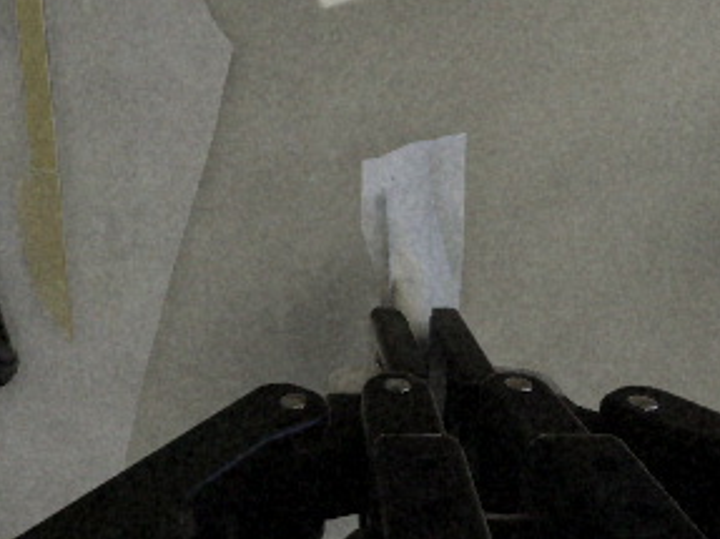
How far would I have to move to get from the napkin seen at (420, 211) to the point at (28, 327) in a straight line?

6.8 inches

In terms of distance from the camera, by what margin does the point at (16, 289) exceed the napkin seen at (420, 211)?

3.1 inches

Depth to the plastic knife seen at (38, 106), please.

9.6 inches

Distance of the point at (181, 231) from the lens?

10.4 inches

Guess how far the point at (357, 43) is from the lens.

10.0 inches

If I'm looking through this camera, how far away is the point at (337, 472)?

4.6 inches

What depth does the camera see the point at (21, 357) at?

10.8 inches

